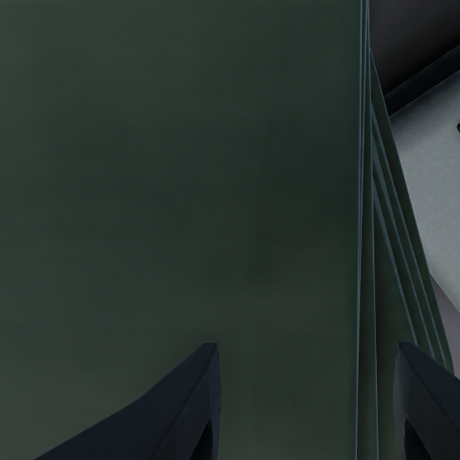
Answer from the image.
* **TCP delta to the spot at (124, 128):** left 35 mm; up 39 mm; forward 24 mm
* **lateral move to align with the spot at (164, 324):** left 31 mm
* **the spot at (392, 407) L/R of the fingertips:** right
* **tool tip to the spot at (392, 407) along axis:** 39 mm
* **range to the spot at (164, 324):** 166 mm
